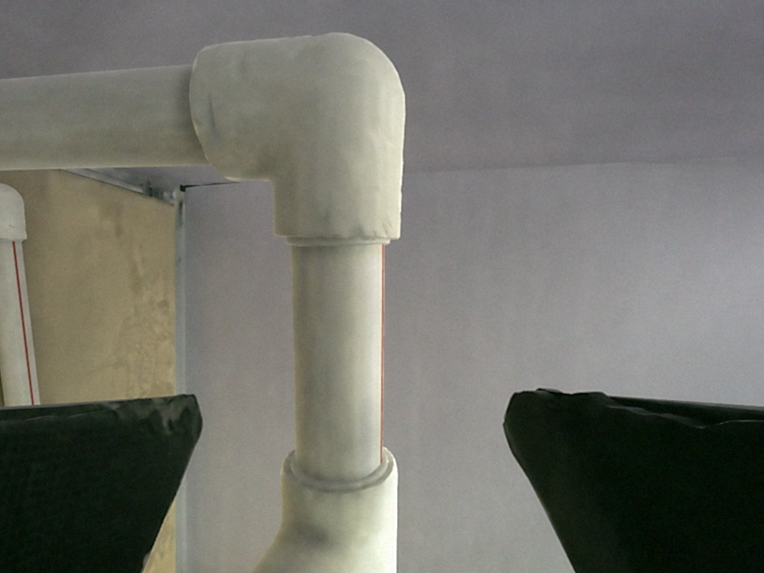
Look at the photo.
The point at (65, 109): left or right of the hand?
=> left
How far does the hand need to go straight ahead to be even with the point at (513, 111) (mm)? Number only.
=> 328
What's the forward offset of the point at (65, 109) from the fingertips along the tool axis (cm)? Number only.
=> 4.1
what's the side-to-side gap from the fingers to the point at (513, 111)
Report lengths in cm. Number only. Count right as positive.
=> 13.9
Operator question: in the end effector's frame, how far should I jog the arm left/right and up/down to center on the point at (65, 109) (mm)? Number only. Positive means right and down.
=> -79, -58
